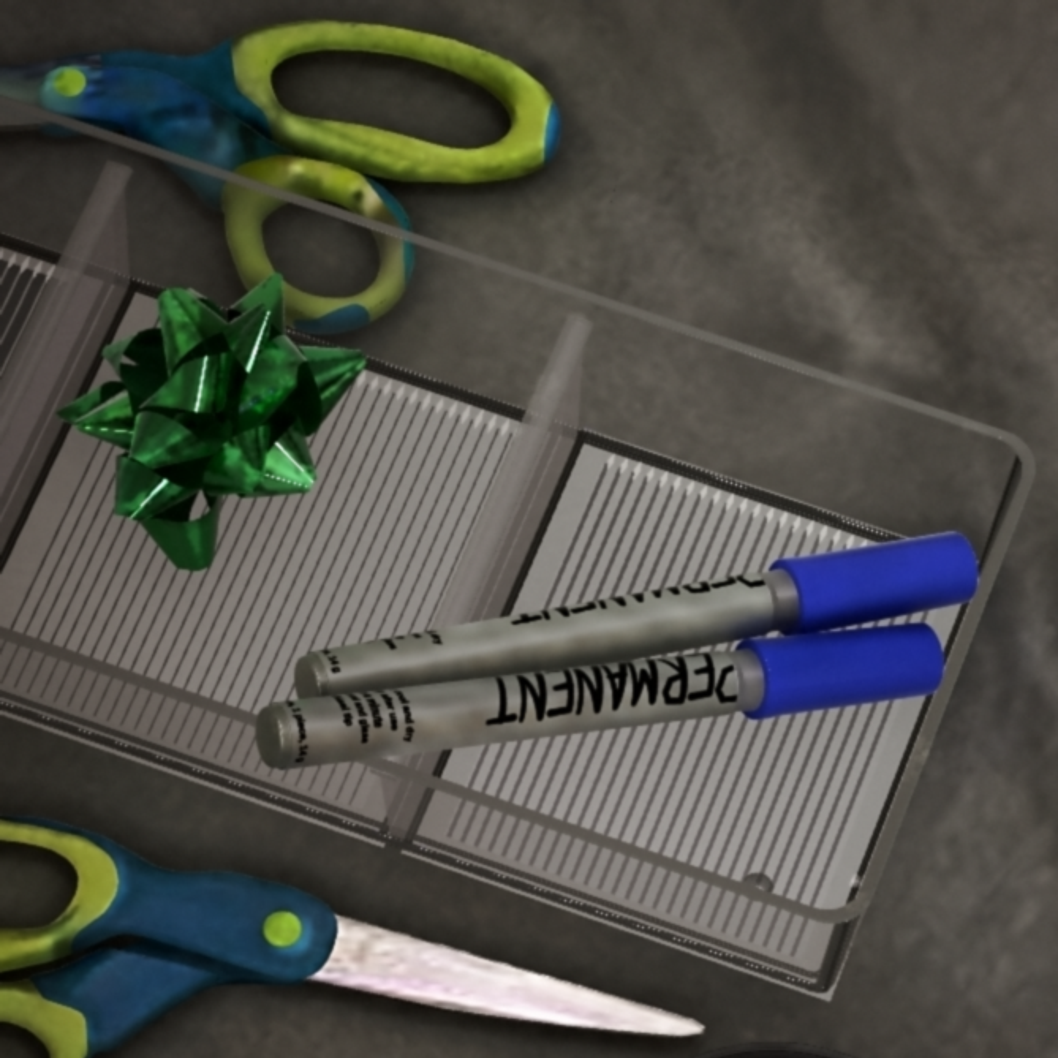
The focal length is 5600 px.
Estimate the camera's range to the green bow. Roughly is fine. Write numbers in words.
Answer: One hundred twenty-eight centimetres
Measure the straight-line distance from the markers @ [487, 704] to the green bow @ [206, 421]. Roughly is fine. Write numbers in words.
Answer: Twelve centimetres
For this image, determine the depth of the markers @ [487, 704]. Roughly is fine. Write numbers in words.
Answer: One hundred twenty-one centimetres
is the markers @ [487, 704] over 3 centimetres wide
Answer: No
